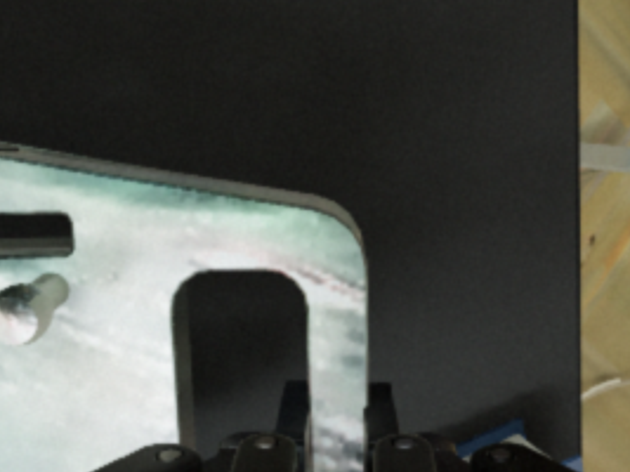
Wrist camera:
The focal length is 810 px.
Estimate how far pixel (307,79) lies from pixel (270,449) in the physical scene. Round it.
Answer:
about 0.17m
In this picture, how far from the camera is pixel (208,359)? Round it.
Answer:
about 0.30m
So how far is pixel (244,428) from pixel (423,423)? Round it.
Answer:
about 0.08m
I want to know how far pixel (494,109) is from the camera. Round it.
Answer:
about 0.33m
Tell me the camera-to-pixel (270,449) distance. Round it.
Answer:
about 0.16m
